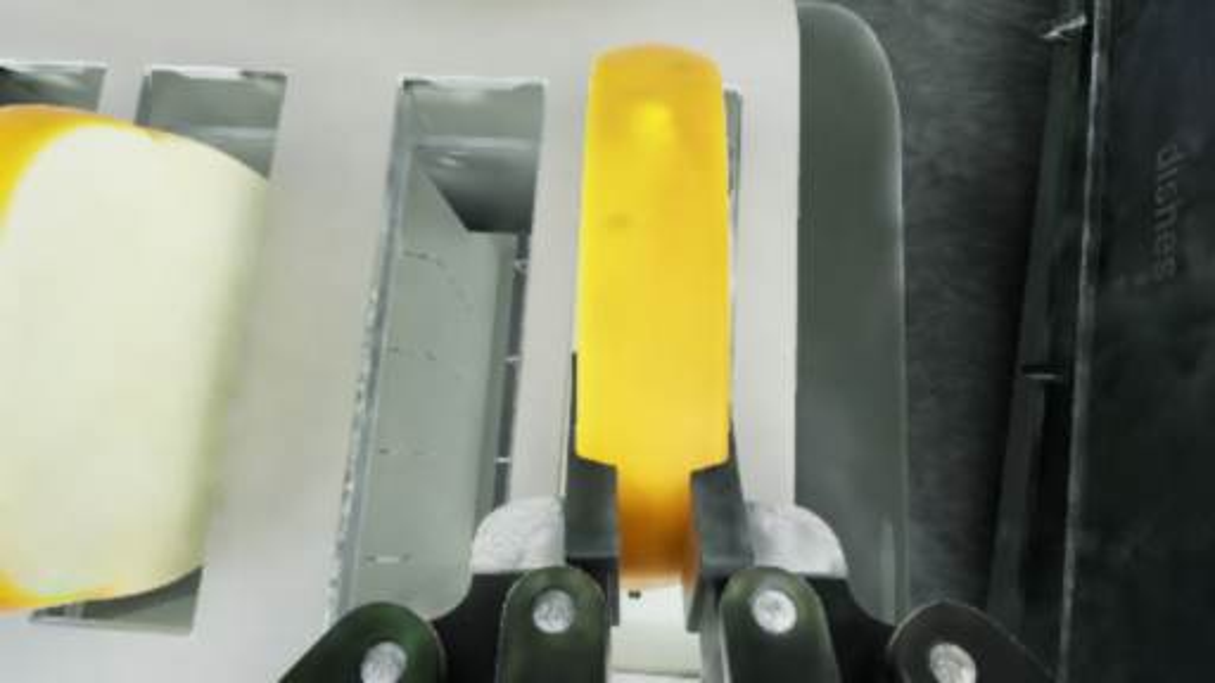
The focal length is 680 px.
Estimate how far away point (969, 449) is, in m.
0.33
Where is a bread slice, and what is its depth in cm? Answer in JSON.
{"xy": [622, 399], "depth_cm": 9.2}
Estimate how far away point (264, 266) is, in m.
0.16
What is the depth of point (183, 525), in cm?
15.2
